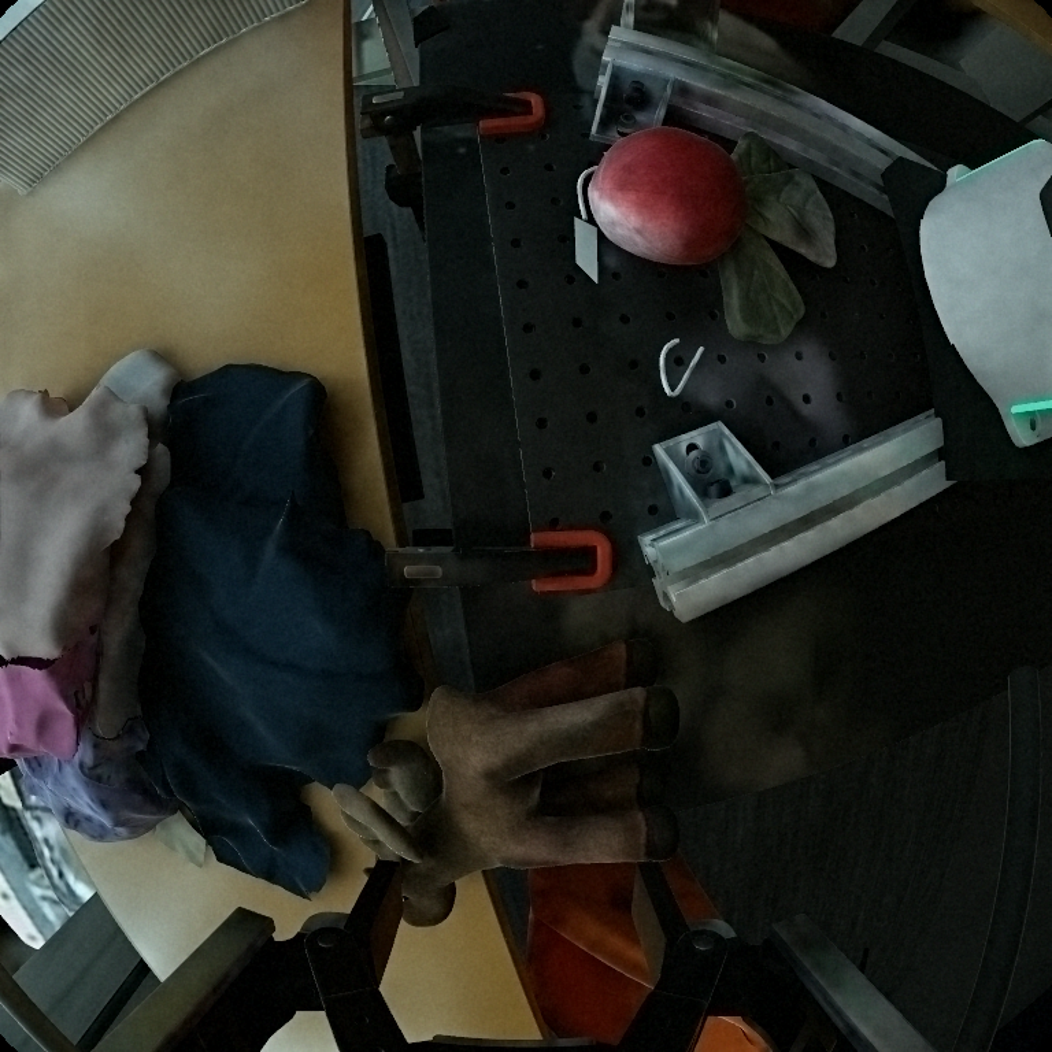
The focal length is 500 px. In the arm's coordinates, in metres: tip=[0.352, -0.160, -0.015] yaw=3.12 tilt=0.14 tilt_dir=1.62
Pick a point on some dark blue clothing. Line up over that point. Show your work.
Dark blue clothing: pixel (234, 737)
Going straight down, the gripper lands at: (519, 771)
Gap right in the picture ≈ -0.173 m
Gap up in the picture ≈ -0.026 m (measured parallel to the ground, though from here the point appears above the landing spot)
Picture right, in the arm's axes = (cos(yaw), sin(yaw)) = (cos(3.12), sin(3.12)) = (-1.000, 0.022)
Picture up, in the arm's axes = (-sin(yaw), cos(yaw)) = (-0.022, -1.000)
Move = gap right * picture right + gap up * picture up = -0.173 * (-1.000, 0.022) + (-0.026) * (-0.022, -1.000) = (0.174, 0.022) m
New position = tip + move = (0.352, -0.160) + (0.174, 0.022) = (0.526, -0.138) m
Length of the move = sqrt(0.174^2 + 0.022^2) = 0.175 m
Lined up to begin with (within 0.02 m)? 0.175 >= 0.02, so no
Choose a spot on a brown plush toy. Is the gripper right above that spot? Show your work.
Brown plush toy: pixel (545, 818)
Going straight down, the gripper lands at: (519, 771)
Gap right in the picture ≈ 0.013 m
Gap up in the picture ≈ -0.043 m
Picture right, in the arm's axes = (cos(yaw), sin(yaw)) = (cos(3.12), sin(3.12)) = (-1.000, 0.022)
Picture up, in the arm's axes = (-sin(yaw), cos(yaw)) = (-0.022, -1.000)
Move = gap right * picture right + gap up * picture up = 0.013 * (-1.000, 0.022) + (-0.043) * (-0.022, -1.000) = (-0.012, 0.043) m
New position = tip + move = (0.352, -0.160) + (-0.012, 0.043) = (0.340, -0.117) m
Length of the move = sqrt((-0.012)^2 + 0.043^2) = 0.045 m
Lined up (within 0.02 m)? 0.045 >= 0.02, so no
